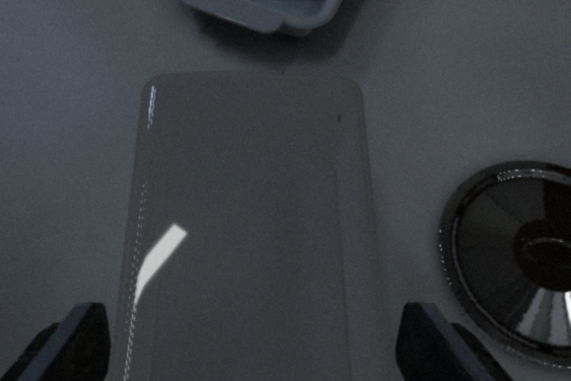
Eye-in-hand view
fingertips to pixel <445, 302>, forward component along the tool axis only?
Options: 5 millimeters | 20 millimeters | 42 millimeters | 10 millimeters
42 millimeters
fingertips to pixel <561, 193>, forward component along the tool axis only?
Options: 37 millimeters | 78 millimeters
78 millimeters
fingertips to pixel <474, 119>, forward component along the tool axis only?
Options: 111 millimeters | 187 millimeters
111 millimeters
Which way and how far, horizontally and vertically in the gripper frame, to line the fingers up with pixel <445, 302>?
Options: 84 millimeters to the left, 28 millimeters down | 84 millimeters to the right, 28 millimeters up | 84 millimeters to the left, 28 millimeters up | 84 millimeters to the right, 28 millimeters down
84 millimeters to the right, 28 millimeters down
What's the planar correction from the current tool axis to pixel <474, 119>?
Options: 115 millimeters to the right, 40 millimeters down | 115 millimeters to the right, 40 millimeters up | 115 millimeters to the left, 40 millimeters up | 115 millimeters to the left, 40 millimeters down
115 millimeters to the right, 40 millimeters up
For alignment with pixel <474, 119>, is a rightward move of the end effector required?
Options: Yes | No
Yes
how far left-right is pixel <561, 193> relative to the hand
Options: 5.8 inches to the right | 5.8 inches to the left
5.8 inches to the right
